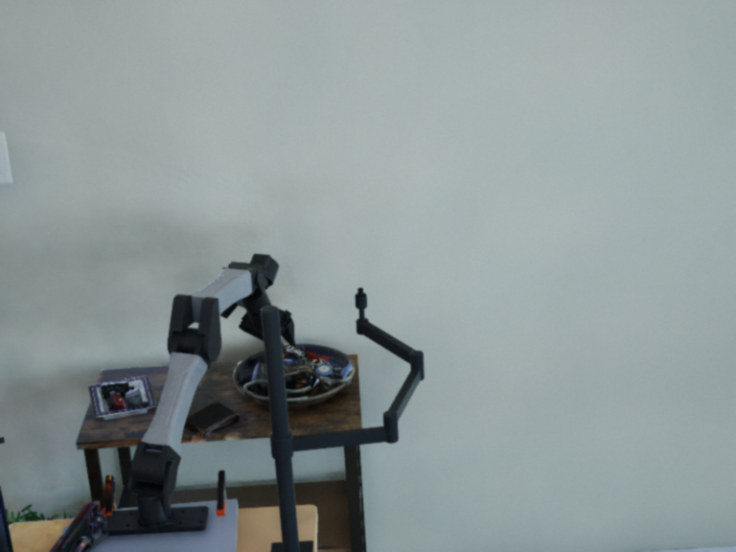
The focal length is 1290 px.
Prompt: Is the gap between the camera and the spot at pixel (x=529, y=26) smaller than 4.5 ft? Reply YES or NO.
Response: NO.

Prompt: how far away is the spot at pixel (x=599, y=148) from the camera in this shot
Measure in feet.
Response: 9.8

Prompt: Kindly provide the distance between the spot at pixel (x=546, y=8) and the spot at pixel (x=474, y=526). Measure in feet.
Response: 4.4

